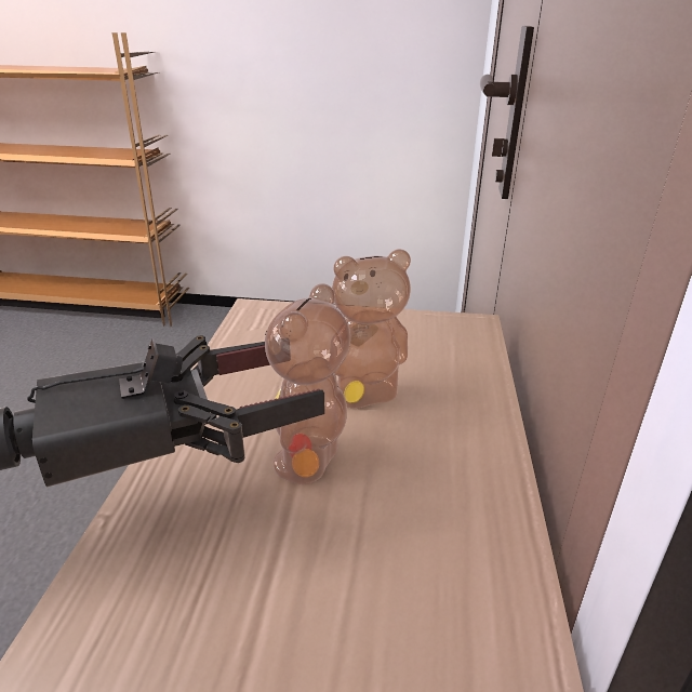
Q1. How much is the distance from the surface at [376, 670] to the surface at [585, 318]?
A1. approx 325 millimetres

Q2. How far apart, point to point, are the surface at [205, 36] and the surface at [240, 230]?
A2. roughly 700 millimetres

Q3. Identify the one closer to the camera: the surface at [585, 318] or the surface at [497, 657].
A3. I'd say the surface at [497, 657].

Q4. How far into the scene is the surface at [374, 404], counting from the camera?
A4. Maybe 665 millimetres.

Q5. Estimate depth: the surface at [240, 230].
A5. The depth is 2358 millimetres.

